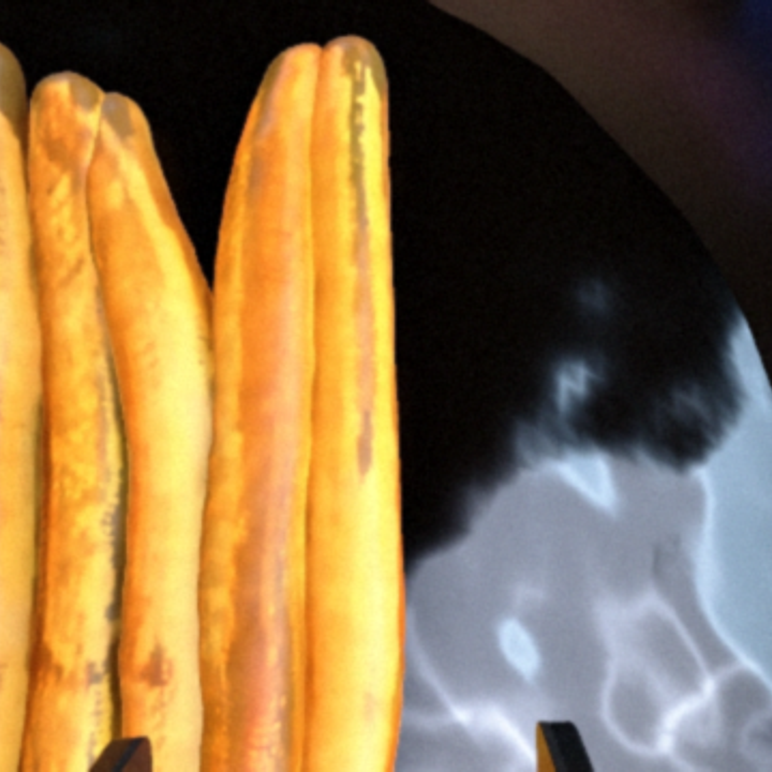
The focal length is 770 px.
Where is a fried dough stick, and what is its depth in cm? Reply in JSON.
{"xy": [284, 438], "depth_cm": 23.9}
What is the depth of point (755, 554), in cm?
26.0
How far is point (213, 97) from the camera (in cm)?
28.8
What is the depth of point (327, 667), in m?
0.234
